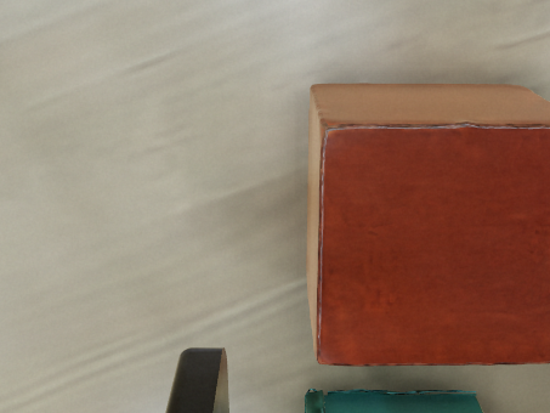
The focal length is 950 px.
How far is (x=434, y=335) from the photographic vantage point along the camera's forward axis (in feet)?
0.617

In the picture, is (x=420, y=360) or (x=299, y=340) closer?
(x=420, y=360)

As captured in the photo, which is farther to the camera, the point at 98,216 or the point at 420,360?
the point at 98,216

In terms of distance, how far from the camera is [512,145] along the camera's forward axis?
17.7 centimetres

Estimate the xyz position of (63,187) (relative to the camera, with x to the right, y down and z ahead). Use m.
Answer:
(-0.051, -0.004, 0.231)

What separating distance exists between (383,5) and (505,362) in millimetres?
86

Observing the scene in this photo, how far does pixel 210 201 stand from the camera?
232 millimetres

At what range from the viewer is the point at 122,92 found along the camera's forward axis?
0.225 metres

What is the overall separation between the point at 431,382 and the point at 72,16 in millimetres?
128

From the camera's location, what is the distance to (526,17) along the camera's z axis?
221 mm

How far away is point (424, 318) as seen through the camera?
0.613 ft

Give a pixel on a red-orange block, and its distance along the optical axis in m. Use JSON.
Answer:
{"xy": [492, 205], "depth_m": 0.181}

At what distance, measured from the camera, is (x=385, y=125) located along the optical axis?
176mm

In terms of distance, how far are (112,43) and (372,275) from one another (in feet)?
0.278

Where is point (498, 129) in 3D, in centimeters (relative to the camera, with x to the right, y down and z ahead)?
(4.2, -1.4, 17.6)

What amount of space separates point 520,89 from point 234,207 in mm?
73

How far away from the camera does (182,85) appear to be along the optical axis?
224mm

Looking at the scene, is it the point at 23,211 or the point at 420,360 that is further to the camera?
the point at 23,211
